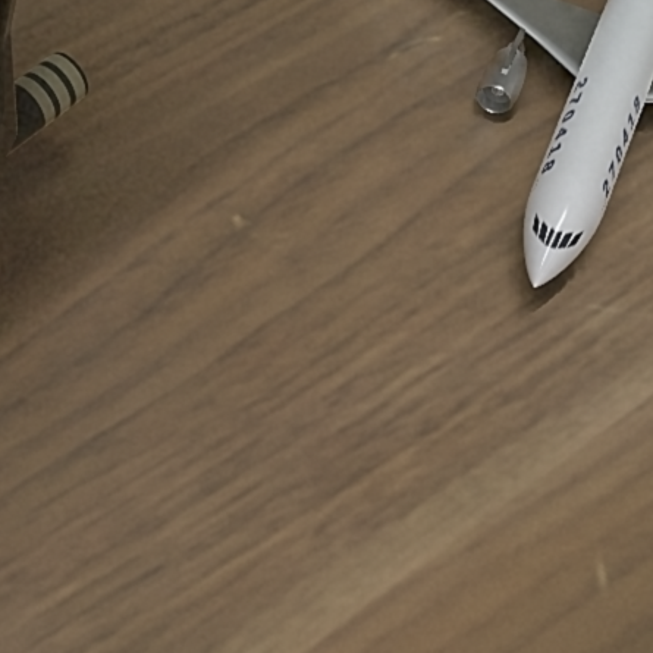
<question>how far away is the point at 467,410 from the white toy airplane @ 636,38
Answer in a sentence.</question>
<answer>The actual distance between the white toy airplane @ 636,38 and the point at 467,410 is close to 88 millimetres.</answer>
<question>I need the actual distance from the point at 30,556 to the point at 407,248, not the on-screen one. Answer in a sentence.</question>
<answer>As the crow flies, the point at 30,556 to the point at 407,248 is 101 millimetres.</answer>
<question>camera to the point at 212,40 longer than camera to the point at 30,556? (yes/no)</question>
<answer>Yes</answer>
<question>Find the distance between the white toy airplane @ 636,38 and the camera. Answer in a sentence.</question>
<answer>The white toy airplane @ 636,38 has a depth from the camera of 362 millimetres.</answer>
